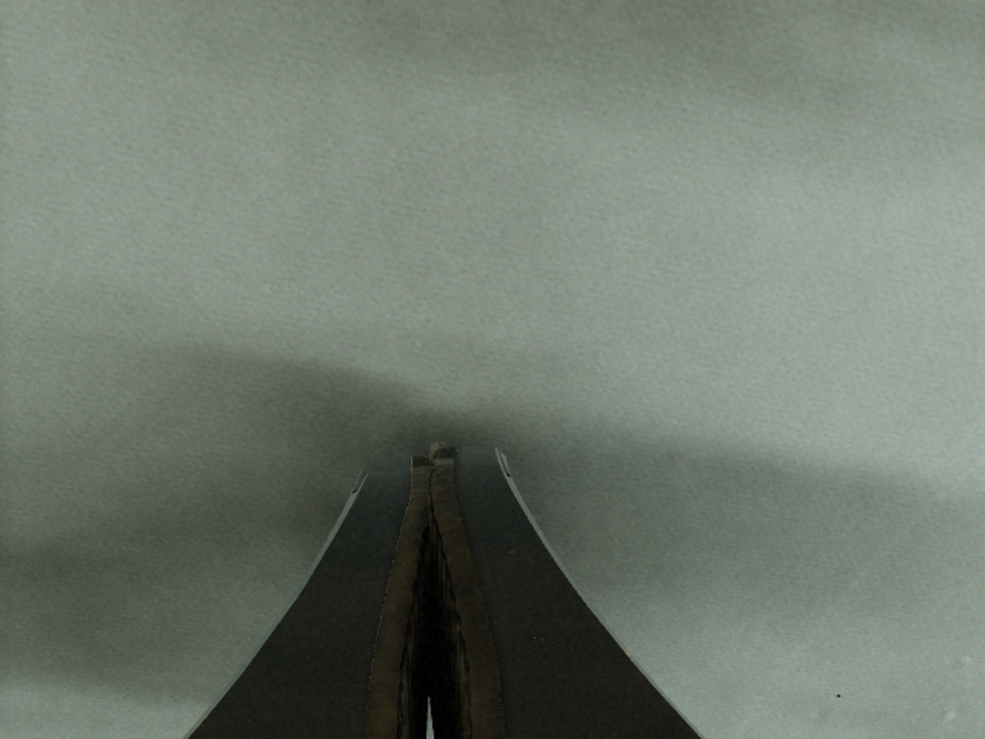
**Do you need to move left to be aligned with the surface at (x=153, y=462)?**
Yep.

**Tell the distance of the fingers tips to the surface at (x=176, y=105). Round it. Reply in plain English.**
From the end effector fingertips to the surface at (x=176, y=105) it is 5 cm.

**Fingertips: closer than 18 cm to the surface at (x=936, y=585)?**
Yep.

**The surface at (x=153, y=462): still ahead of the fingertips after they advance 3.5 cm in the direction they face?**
Nope.

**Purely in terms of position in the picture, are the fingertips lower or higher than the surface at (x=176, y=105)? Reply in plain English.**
In the picture, the fingertips appear lower than the surface at (x=176, y=105).

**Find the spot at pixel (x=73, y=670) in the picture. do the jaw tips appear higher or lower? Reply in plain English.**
In the picture, the jaw tips appear higher than the spot at pixel (x=73, y=670).

